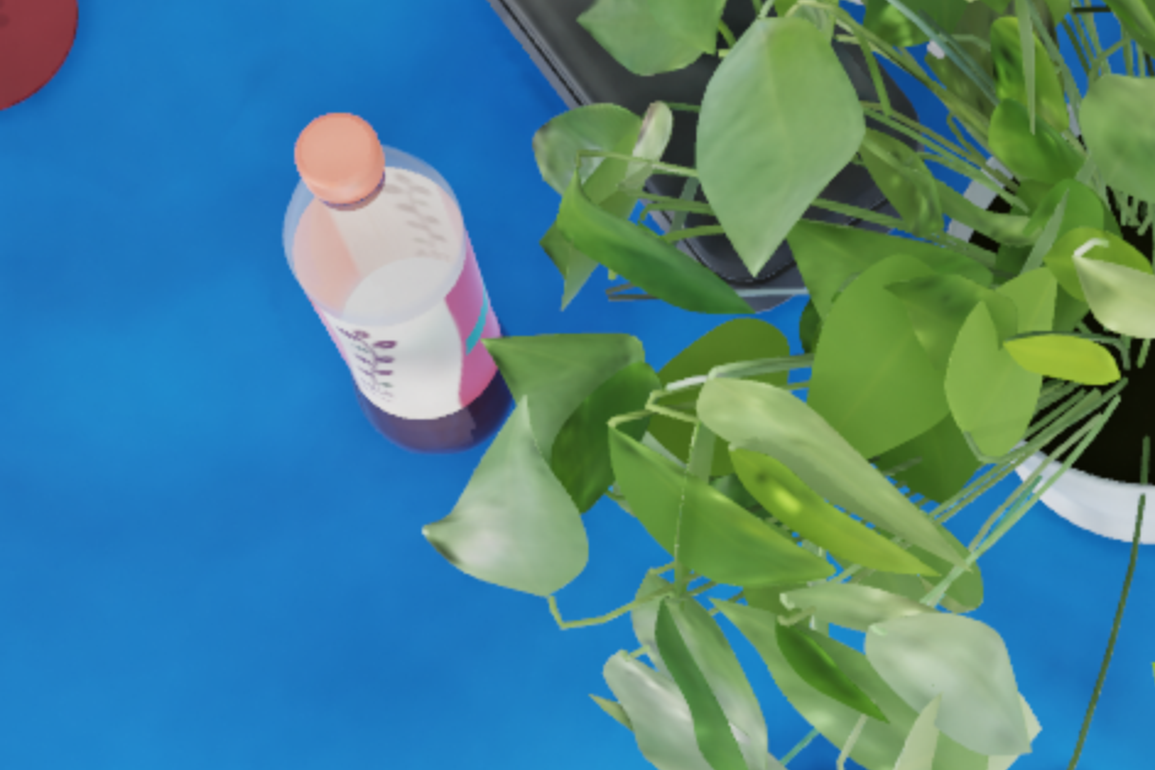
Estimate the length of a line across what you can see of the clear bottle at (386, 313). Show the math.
Real size ≈ 6.2 cm
Opposite edges: (331, 337), (480, 274)
Size in the image = √((480 − 331)² + (337 − 274)²) = 162 px
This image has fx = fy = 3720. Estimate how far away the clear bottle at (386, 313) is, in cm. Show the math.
Depth = focal length × real size ÷ size in the image = 3720 × 6.2 ÷ 162 = 142.4 cm
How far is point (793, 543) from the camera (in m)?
1.243
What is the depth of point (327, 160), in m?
1.306
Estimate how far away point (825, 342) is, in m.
1.269
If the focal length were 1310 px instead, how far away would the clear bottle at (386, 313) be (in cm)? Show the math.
Depth = focal length × real size ÷ size in the image = 1310 × 6.2 ÷ 162 = 50.1 cm
